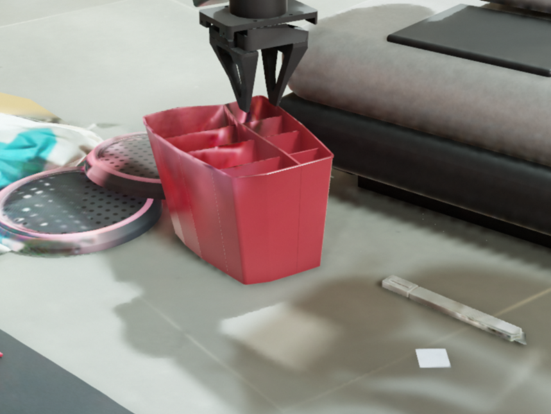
Please compute the straight-line distance between the silver utility knife @ (x=396, y=286) and the spot at pixel (x=423, y=36). Give it in cm. Number only.

28

how far apart the red plastic bin @ (x=233, y=185) and the white paper square @ (x=424, y=359)
Give it in cm. Number only.

25

Compute the depth of the silver utility knife @ (x=396, y=286) in camera coordinates. Give it in cm. Number only.

115

What is the direct line distance between the spot at pixel (x=50, y=122) and the spot at pixel (x=292, y=4)? Give it in cm. Number only.

56

